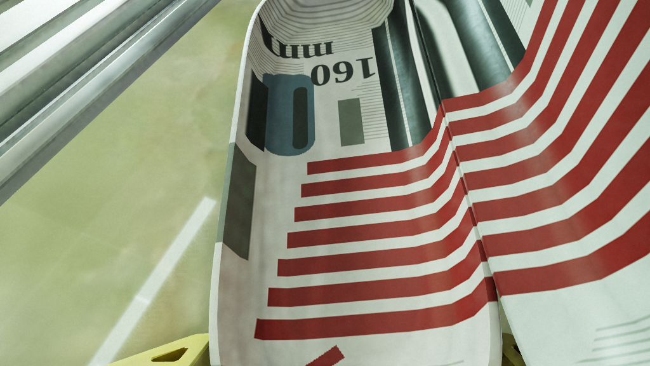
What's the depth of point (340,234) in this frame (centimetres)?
about 11.1 cm
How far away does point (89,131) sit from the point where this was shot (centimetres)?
about 14.9 cm
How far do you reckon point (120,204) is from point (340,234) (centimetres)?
about 7.6 cm
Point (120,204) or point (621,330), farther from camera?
point (120,204)
